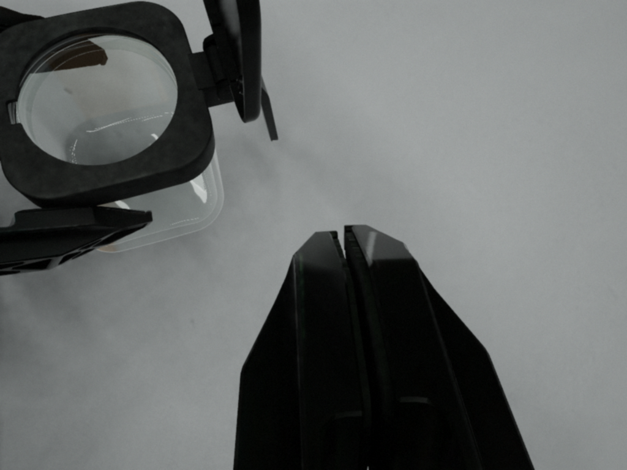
[request] which is nearer, the point at (193, 125) or the clear jar at (80, 125)
[reply] It's the point at (193, 125).
[request] 7.1 inches — is the point at (279, 320) closer than that to the camera? True or false?
[reply] true
[request] Let me check the distance from the clear jar at (80, 125) to the point at (193, 125).
[reply] About 4 inches, straight-line.
[request] Give the range difference of the point at (78, 229) relative to the point at (358, 374).
[reply] It's 5 inches farther away.
[request] Say the depth of the point at (15, 15).
[reply] 8 inches from the camera.
[request] Can you tell how far the point at (74, 229) is from the camera?
[reply] Close to 7 inches.
